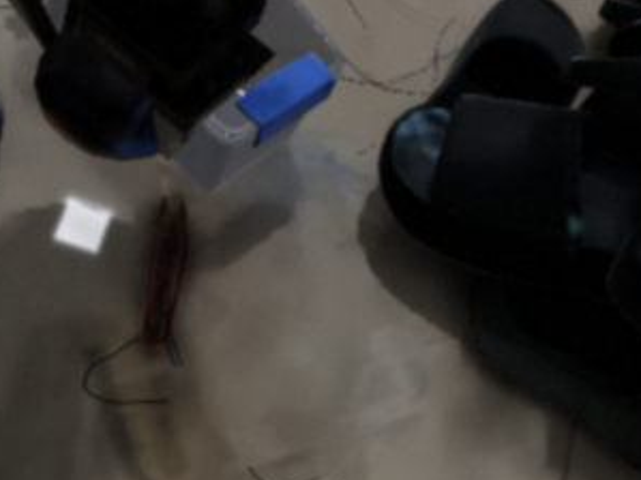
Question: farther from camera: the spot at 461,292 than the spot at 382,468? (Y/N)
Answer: Y

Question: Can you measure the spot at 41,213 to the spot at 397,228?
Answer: 25.1 cm

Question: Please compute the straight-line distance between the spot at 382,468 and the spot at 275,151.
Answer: 23.2 cm

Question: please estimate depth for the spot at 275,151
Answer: 59.4 cm

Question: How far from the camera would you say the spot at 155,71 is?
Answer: 35.8 cm

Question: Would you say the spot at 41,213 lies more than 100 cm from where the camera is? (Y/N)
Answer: N

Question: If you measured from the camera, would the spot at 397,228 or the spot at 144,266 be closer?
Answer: The spot at 144,266

